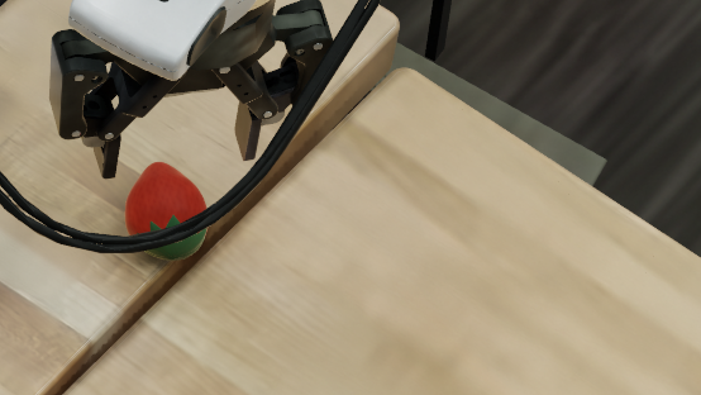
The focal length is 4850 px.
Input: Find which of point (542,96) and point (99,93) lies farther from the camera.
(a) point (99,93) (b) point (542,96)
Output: b
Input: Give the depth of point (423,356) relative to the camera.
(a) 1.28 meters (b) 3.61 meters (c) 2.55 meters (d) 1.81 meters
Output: c
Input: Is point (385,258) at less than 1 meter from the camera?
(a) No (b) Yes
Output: a
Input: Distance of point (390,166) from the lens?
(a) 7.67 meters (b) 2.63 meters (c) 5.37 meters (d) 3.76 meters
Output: b
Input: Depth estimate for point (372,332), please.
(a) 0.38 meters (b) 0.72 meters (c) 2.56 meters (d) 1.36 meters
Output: c
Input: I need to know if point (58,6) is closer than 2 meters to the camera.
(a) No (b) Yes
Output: a
